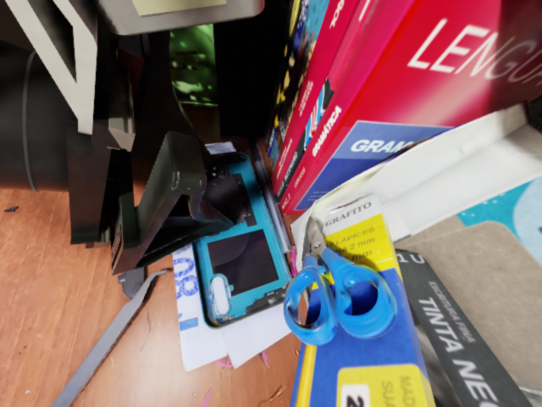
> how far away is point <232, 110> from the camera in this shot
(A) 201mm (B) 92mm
(A) 201mm
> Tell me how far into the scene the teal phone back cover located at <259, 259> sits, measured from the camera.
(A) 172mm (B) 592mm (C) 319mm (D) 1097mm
(A) 172mm
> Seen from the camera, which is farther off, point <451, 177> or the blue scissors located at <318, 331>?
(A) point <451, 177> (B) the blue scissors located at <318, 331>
(A) point <451, 177>
